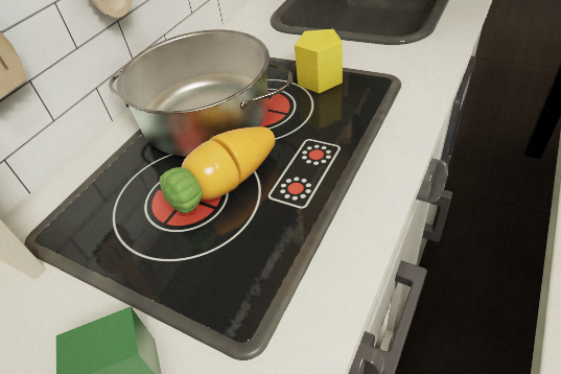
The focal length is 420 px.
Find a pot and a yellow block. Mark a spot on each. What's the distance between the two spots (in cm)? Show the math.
Pot: at (219, 70), depth ≈ 39.1 cm
Yellow block: at (309, 47), depth ≈ 34.7 cm
Offset across the image ≈ 7.8 cm
Depth offset = 39.1 - 34.7 = 4.4 cm
Straight-line distance = √(offset across the image² + depth offset²) = √(7.8² + 4.4²) = 9.0 cm
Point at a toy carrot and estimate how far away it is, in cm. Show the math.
Position in the image: (251, 147)
Opposite edges: (236, 129), (260, 164)
Size in the image = √((260 - 236)² + (164 - 129)²) = 42 px
Physical size ≈ 3.0 cm
Depth = focal length · physical size / size in the image = 420 · 3.0 / 42 = 30.0 cm
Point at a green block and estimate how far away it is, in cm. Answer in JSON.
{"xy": [96, 361], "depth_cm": 19.0}
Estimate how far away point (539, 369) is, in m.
0.304
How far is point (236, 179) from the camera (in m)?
0.281
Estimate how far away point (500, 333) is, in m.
0.745
